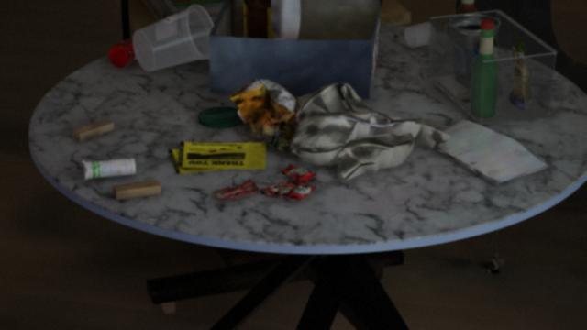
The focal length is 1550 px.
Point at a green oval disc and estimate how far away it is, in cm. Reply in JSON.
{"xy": [214, 118], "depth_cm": 283.7}
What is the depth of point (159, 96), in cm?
295.4
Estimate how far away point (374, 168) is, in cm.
261.3
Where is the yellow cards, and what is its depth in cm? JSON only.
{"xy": [257, 159], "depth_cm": 268.5}
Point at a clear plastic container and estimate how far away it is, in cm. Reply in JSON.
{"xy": [164, 35], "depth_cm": 303.4}
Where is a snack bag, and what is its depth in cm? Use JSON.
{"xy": [271, 120], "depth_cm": 275.7}
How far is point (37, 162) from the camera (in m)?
2.696
